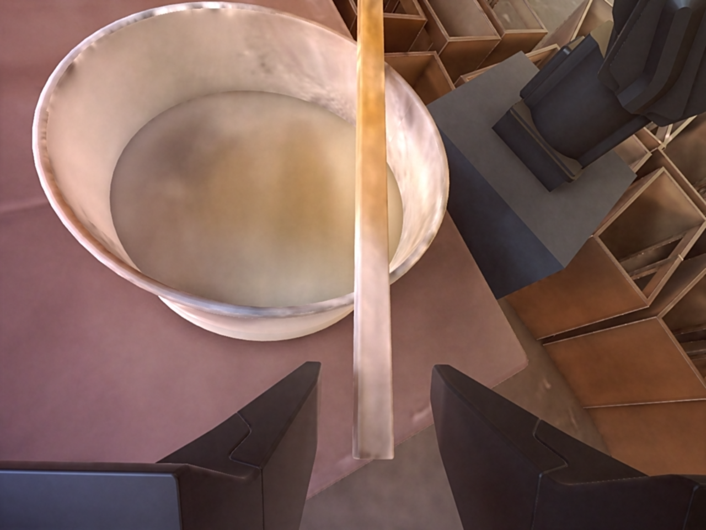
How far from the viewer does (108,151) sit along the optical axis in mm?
147

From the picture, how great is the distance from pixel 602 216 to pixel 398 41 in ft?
1.568

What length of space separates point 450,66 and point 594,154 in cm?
49.3

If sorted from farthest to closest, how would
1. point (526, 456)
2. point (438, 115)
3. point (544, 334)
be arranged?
1. point (544, 334)
2. point (438, 115)
3. point (526, 456)

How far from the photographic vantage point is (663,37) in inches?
7.55

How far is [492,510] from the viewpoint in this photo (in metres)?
0.072

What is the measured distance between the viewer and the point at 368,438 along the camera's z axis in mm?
106

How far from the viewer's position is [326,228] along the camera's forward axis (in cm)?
17.5

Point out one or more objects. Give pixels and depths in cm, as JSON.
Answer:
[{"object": "white round container", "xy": [246, 105], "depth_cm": 18.4}]

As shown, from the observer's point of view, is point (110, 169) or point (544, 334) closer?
point (110, 169)

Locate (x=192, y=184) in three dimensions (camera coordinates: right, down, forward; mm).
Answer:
(-61, -31, 161)

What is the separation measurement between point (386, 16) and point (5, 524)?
677 mm

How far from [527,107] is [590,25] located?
2.824 feet

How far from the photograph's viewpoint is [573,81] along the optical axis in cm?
25.1

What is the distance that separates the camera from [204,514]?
4.0cm

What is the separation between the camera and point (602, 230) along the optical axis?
0.585 m

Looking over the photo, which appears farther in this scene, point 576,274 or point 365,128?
point 576,274

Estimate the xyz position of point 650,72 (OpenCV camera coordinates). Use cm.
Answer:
(14.5, -9.4, 20.5)
